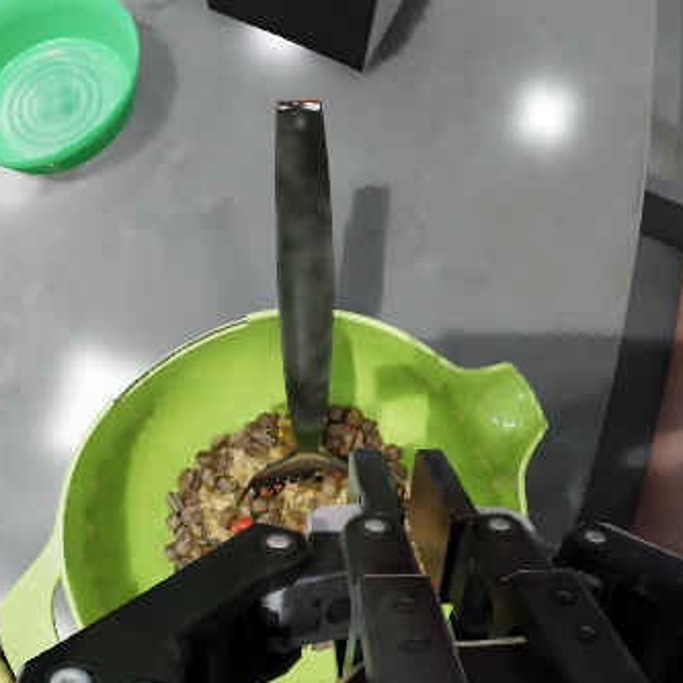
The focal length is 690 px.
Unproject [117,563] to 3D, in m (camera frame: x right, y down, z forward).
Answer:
(-0.101, 0.103, 0.292)

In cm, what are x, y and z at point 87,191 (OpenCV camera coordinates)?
(-14.1, -8.5, 36.0)

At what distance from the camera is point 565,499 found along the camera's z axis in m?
0.355

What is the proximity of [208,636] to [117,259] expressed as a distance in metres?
0.294

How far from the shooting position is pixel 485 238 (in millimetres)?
375

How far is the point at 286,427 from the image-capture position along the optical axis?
13.02 inches

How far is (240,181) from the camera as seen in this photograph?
1.209 ft

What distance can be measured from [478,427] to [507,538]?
0.558ft

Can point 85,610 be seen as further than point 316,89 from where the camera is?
No

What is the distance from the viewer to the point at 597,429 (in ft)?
1.191

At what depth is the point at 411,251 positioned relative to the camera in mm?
370

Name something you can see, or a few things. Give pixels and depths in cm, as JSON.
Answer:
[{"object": "black ladle", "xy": [310, 327], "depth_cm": 26.4}, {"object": "small green bowl", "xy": [3, 68], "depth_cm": 36.4}]

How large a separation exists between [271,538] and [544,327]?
0.287 meters

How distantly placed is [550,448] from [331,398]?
0.412 ft

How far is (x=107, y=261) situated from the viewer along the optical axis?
1.165 ft

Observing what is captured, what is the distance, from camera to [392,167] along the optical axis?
1.237 feet
